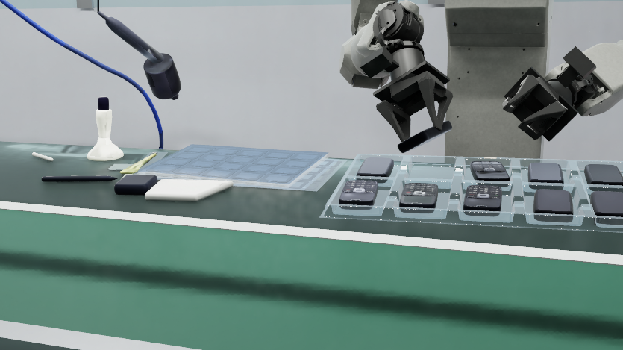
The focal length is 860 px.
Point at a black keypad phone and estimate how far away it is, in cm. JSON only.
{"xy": [408, 191], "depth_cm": 132.3}
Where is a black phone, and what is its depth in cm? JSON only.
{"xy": [434, 133], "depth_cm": 127.9}
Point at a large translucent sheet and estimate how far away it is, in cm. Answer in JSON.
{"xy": [227, 169], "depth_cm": 150.6}
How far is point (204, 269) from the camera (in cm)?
109.0
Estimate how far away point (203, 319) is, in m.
0.95
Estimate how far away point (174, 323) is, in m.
0.94
